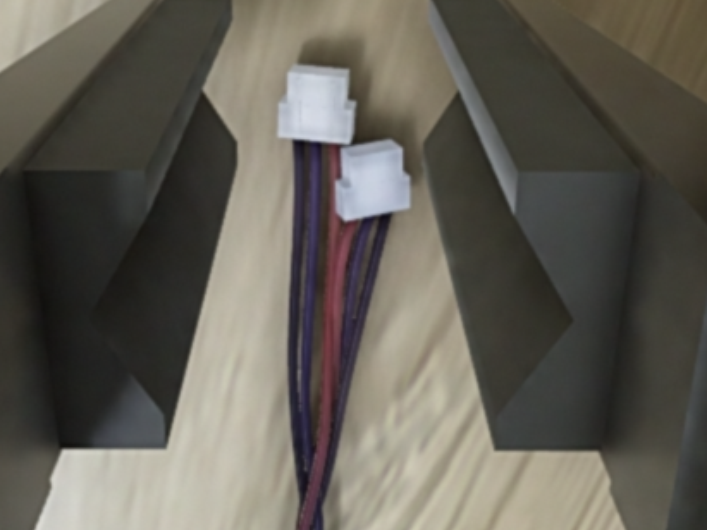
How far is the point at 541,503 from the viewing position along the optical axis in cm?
16.4

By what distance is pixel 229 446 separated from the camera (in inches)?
6.18

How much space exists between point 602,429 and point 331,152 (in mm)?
71

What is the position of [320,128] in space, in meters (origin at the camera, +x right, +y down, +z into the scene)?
(-0.004, -0.019, 0.126)

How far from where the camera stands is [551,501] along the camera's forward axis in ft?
0.54

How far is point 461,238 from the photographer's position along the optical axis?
0.288 feet

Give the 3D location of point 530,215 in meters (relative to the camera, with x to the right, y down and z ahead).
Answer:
(0.011, -0.003, 0.059)

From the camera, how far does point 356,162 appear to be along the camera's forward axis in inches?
5.01

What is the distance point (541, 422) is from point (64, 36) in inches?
2.10

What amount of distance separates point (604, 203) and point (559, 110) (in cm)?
1.2

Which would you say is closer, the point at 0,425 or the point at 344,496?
the point at 0,425

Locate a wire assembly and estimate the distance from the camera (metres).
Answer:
[308,93], 0.124 metres

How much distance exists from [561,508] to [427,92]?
78 millimetres

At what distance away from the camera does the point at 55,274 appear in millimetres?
60

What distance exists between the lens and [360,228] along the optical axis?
135 millimetres

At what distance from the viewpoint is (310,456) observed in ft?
0.50
